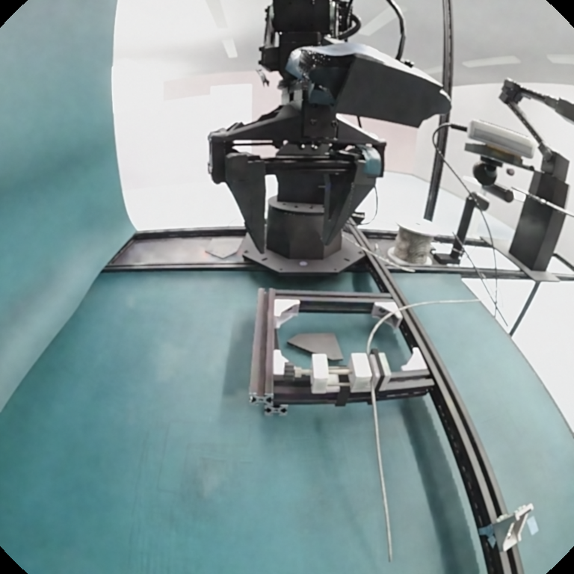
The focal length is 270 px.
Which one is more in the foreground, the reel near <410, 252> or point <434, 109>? point <434, 109>
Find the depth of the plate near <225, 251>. roughly 510 millimeters
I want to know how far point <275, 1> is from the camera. roughly 118 millimeters
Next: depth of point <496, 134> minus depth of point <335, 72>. roughly 110 millimeters
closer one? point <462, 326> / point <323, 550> point <323, 550>
